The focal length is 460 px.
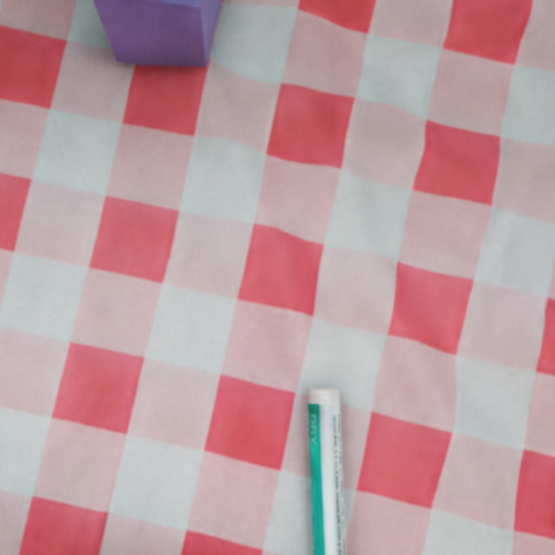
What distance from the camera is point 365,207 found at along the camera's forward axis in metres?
0.26

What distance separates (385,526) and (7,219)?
255mm

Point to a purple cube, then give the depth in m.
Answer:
[191, 3], 0.215 m

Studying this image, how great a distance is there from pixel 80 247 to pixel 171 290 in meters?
0.05

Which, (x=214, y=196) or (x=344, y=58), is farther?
(x=344, y=58)

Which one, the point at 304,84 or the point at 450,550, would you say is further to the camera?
the point at 304,84

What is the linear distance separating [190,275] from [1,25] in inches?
6.88

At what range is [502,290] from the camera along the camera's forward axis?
25.7 cm

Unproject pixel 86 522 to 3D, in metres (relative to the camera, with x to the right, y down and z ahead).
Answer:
(-0.098, 0.125, 0.209)

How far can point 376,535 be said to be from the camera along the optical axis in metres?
0.23

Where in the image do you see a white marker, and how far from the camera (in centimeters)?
[334, 518], 20.9 centimeters

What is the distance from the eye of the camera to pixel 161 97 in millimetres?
256

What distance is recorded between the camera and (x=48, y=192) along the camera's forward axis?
0.793 feet

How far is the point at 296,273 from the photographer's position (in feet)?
0.80

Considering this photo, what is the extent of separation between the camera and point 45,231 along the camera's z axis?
0.24m

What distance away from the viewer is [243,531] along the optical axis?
0.22 meters

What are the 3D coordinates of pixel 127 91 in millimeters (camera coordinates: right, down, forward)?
(-84, -100, 255)

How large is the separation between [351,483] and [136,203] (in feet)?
0.61
